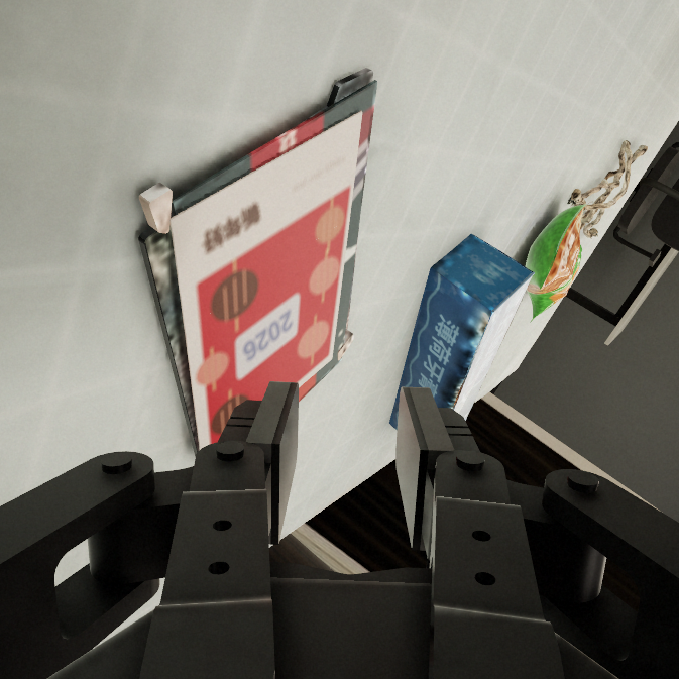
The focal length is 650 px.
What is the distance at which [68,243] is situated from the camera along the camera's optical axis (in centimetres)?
17.6

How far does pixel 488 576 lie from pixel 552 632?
13 mm

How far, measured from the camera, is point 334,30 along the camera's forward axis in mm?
211

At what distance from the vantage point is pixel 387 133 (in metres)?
0.275

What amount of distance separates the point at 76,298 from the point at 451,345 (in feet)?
0.995

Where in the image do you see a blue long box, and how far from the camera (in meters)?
(462, 284), 0.417 meters

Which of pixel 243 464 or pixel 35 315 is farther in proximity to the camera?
pixel 35 315

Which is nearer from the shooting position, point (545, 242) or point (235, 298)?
point (235, 298)

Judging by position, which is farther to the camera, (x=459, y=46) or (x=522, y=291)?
(x=522, y=291)

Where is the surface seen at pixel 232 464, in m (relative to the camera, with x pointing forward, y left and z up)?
(0.111, 0.018, -0.022)

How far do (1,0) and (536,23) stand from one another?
28.0cm

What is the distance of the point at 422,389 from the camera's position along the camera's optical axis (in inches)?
6.00

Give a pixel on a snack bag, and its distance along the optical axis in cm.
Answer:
(551, 262), 57.5 cm

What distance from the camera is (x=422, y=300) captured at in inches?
17.62

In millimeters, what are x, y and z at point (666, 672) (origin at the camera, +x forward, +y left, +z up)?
(89, -45, -46)

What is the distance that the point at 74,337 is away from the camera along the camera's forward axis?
0.198 meters

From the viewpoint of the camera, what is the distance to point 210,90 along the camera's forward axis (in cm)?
18.4

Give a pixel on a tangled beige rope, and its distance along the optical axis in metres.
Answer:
(605, 184), 0.682 metres

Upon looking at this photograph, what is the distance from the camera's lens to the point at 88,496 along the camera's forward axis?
10.0cm

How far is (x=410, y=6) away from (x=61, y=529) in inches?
8.44
